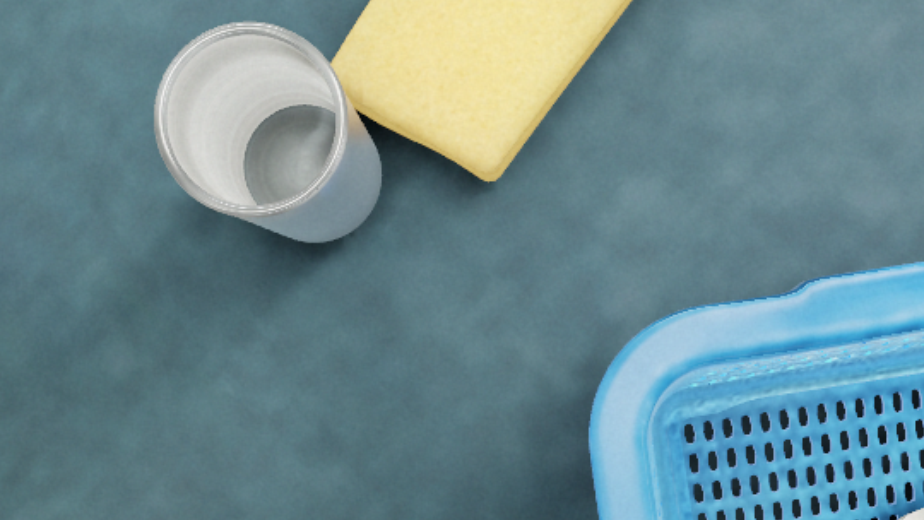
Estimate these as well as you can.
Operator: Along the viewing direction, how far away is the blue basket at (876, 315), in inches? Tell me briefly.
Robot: The blue basket at (876, 315) sits 9.5 inches from the camera.
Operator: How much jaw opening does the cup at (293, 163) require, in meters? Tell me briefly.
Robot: The cup at (293, 163) is approximately 0.053 meters in width.
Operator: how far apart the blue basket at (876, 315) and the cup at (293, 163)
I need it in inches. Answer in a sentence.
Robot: The vector from the blue basket at (876, 315) to the cup at (293, 163) has a length of 8.1 inches.
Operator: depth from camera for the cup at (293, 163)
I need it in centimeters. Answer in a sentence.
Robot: The distance between the lens and the cup at (293, 163) is 32.5 centimeters.
